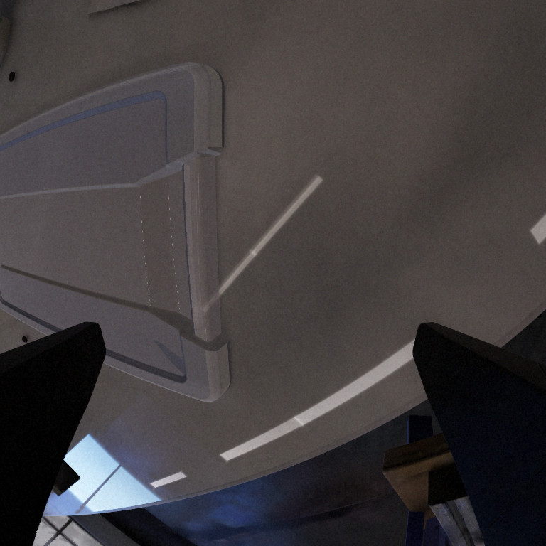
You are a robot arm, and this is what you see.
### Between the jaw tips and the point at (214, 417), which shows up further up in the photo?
The jaw tips.

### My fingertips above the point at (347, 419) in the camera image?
Yes.

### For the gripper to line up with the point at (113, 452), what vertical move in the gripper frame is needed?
Down by 0.225 metres.

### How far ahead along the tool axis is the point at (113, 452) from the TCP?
Approximately 0.122 metres.

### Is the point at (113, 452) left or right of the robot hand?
Left.

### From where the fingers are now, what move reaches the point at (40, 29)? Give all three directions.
Left by 0.157 metres, up by 0.164 metres, forward by 0.115 metres.

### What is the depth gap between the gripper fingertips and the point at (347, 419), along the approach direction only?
Approximately 0.043 metres.

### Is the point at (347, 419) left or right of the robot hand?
Right.

